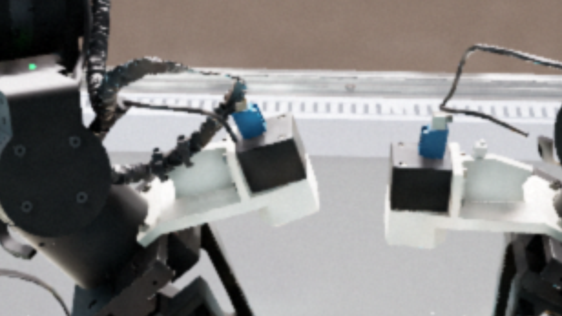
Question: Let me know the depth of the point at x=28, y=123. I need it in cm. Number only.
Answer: 98.4

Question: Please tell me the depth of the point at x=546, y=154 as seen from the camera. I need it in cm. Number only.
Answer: 102.7

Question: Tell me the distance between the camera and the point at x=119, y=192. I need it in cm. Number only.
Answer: 108.8

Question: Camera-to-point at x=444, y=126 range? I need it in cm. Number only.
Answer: 107.1

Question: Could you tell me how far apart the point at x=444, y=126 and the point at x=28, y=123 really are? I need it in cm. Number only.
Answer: 21.7

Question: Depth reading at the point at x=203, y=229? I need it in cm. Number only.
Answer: 114.3

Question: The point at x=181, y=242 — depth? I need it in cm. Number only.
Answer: 109.3

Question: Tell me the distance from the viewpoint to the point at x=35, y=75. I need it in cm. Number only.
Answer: 102.6

